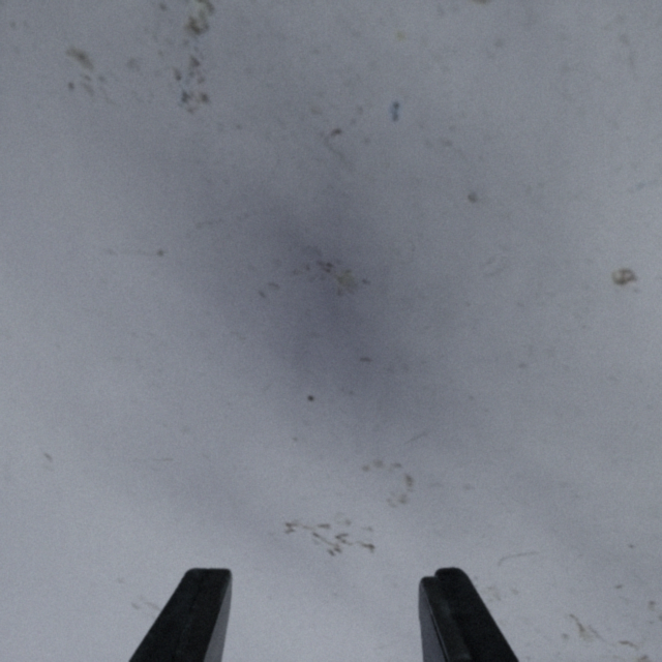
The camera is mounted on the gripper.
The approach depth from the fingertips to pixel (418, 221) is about 59 mm.
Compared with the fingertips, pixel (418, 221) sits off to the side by 24 mm to the right.
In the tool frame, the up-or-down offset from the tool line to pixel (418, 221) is 76 mm up.
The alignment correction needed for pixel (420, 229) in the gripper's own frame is 25 mm to the right and 74 mm up.
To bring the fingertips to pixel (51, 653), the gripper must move 183 mm to the left, 221 mm down and 242 mm forward.
